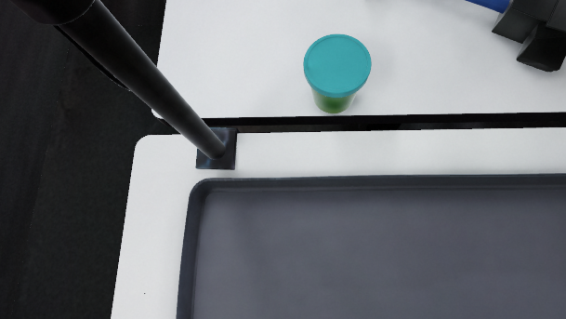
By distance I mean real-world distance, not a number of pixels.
Input: Straight-line distance, the point at (542, 122) to the point at (307, 221)?
Output: 1.180m
Input: Straight-line distance, the point at (35, 96) to the point at (49, 129)?
Output: 0.174m
Input: Straight-line distance, the point at (360, 237) to the point at (390, 128)?
Output: 0.515m
Input: i need the depth for the point at (369, 138)
Output: 0.395m
Input: Would you say the point at (390, 128) or the point at (49, 129) is farther from the camera?
Output: The point at (49, 129)
